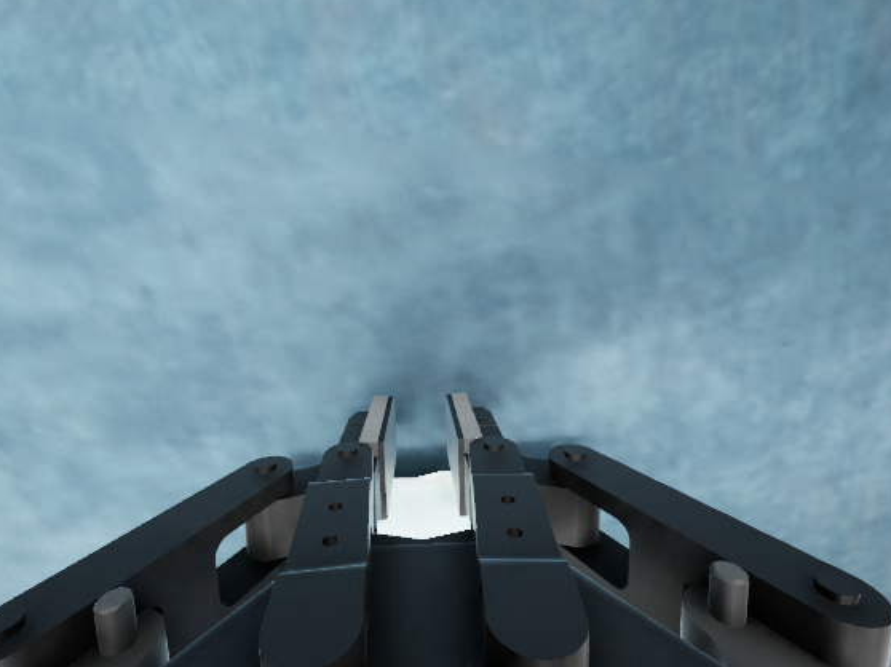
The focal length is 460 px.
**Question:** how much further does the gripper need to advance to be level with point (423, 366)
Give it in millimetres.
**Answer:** Approximately 9 mm.

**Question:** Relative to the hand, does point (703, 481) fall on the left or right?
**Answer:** I'm going with right.

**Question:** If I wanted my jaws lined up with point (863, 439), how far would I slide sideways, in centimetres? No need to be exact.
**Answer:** Around 17 cm right.

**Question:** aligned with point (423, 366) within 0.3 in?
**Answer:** nope

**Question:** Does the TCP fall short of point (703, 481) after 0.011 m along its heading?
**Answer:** yep

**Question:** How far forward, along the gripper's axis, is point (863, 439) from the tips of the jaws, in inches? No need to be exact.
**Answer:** About 1 in, forward only.

